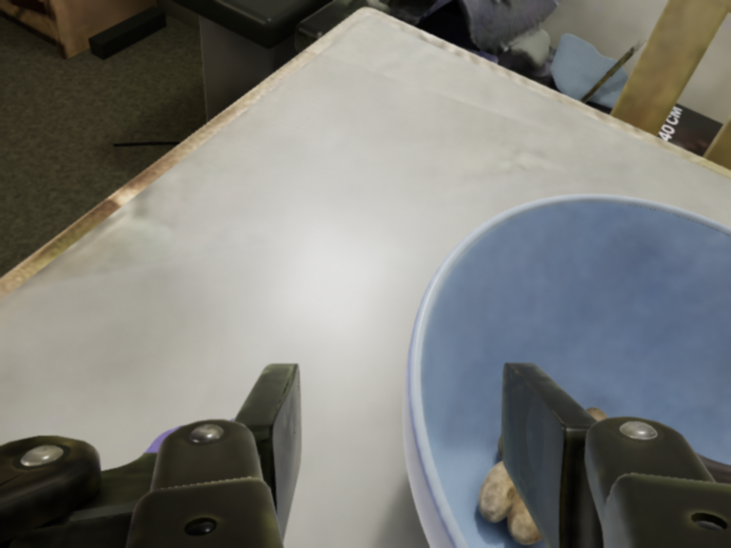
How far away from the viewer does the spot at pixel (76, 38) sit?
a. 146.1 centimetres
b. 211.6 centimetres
a.
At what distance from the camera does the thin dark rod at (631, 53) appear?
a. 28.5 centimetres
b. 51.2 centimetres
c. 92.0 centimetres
c.
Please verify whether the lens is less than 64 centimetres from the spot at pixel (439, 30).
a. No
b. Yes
a.
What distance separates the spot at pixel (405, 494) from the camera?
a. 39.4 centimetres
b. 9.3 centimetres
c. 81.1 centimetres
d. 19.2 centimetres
d.
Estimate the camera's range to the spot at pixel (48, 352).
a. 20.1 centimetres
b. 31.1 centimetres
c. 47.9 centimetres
a.
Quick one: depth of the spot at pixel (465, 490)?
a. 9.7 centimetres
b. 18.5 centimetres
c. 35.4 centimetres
b.
